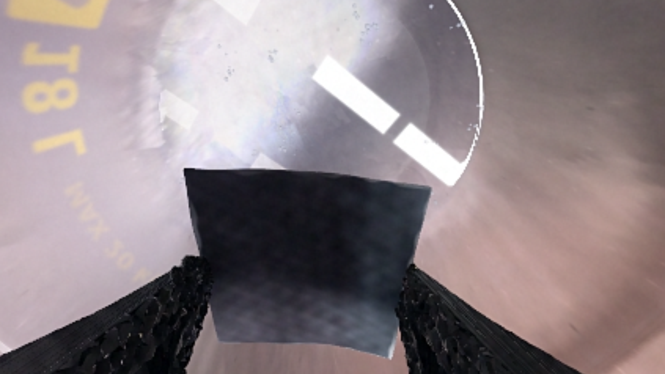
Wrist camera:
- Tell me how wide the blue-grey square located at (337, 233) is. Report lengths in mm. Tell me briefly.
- The width of the blue-grey square located at (337, 233) is 66 mm.
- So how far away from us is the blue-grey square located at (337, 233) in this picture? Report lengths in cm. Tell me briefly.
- The camera sees the blue-grey square located at (337, 233) at a depth of 8.7 cm.
